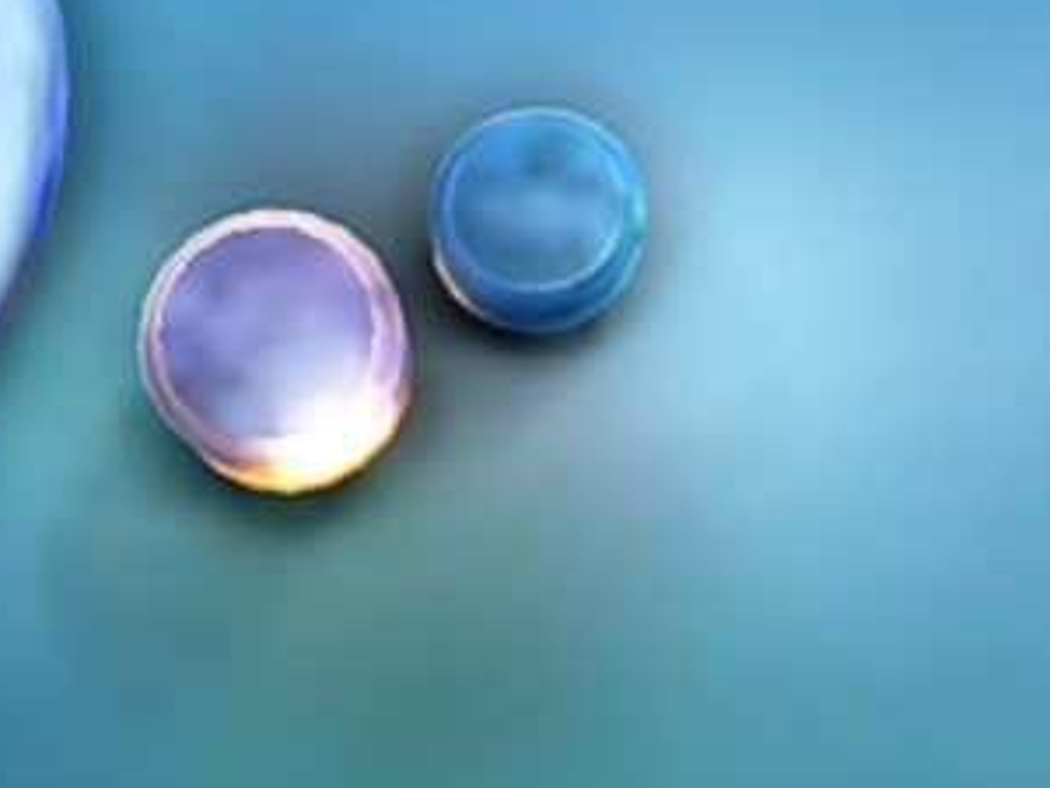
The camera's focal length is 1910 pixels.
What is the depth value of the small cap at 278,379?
The depth of the small cap at 278,379 is 21.9 centimeters.
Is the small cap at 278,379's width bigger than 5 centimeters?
No
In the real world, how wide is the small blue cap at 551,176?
To fit around the small blue cap at 551,176, the fingers should spread 2.6 centimeters.
